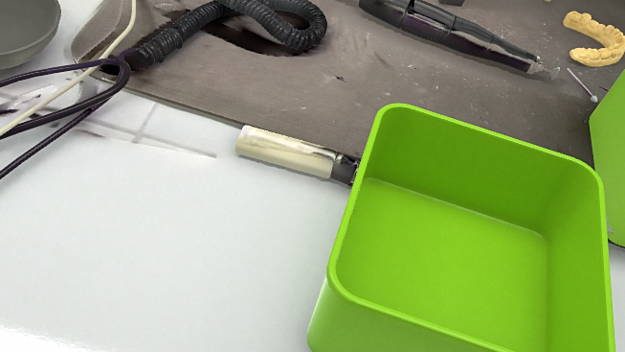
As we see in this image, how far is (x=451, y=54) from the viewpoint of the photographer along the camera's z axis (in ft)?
1.630

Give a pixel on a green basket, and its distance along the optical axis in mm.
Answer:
(515, 272), 359 mm

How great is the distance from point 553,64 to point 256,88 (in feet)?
0.868

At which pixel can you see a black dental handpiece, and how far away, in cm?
(436, 28), 48.4 cm

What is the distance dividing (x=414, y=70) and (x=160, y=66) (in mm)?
196

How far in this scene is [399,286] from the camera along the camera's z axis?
13.38 inches

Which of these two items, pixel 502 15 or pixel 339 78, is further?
pixel 502 15

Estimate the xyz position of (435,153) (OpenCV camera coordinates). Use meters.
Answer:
(0.075, -0.013, 0.361)

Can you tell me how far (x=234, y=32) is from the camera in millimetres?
468

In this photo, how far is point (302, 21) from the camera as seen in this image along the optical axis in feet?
1.615

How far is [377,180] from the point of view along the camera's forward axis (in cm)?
38.8

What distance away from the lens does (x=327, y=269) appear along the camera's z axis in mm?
264

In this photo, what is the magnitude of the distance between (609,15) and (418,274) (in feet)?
1.296

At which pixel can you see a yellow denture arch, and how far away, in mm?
(612, 40), 535 mm

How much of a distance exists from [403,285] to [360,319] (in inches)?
3.12

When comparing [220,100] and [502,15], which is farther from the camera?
[502,15]

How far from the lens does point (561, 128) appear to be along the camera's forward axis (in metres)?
0.457

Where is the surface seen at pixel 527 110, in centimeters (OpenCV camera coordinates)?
(16.9, -5.1, 46.4)

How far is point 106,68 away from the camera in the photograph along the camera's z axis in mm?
418

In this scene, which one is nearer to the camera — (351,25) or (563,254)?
(563,254)
